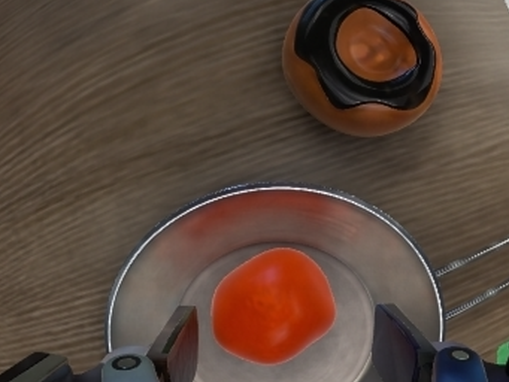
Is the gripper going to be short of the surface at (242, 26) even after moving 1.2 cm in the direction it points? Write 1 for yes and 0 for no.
1
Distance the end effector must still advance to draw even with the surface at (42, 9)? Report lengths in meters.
0.021 m
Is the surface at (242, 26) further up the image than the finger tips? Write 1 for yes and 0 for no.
1
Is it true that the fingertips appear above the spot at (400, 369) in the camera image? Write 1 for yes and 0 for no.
1
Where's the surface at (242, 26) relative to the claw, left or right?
Left
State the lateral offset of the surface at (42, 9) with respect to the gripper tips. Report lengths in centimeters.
Left 11.7 cm
